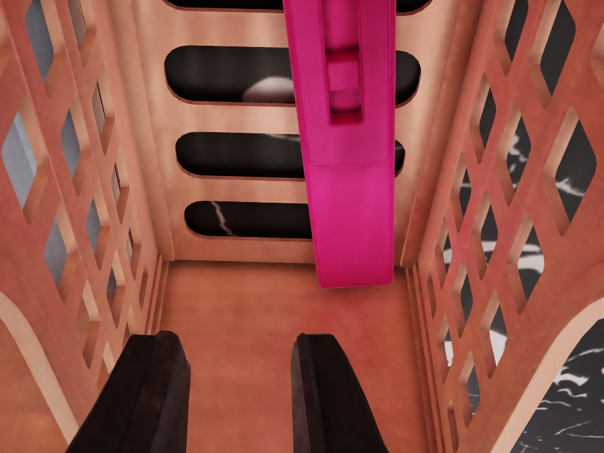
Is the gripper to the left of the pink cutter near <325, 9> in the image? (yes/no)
yes
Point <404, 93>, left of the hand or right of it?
right
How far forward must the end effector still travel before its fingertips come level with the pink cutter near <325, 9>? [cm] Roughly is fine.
about 6 centimetres
